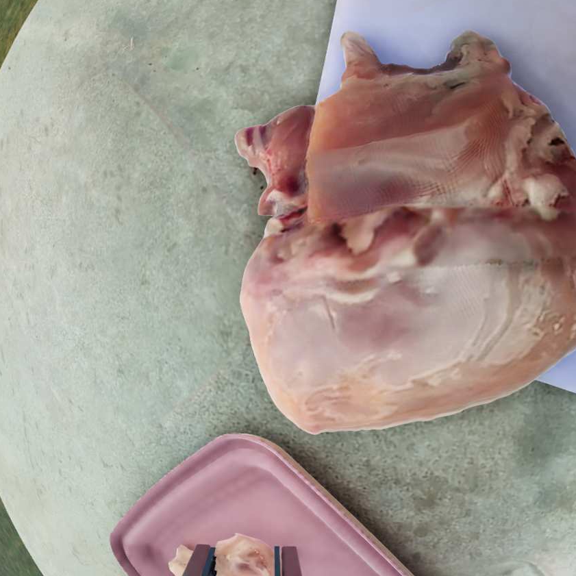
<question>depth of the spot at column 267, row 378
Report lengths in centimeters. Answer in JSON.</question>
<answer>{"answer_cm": 10.9}</answer>
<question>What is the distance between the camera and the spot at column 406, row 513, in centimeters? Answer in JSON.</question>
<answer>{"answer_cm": 13.1}</answer>
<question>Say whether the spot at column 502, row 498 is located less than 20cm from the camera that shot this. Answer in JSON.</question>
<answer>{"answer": true}</answer>
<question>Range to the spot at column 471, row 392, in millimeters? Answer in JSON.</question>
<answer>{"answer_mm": 82}</answer>
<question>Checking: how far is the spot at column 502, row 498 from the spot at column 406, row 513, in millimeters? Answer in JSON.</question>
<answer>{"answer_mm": 37}</answer>
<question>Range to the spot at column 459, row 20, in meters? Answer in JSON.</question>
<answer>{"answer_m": 0.102}</answer>
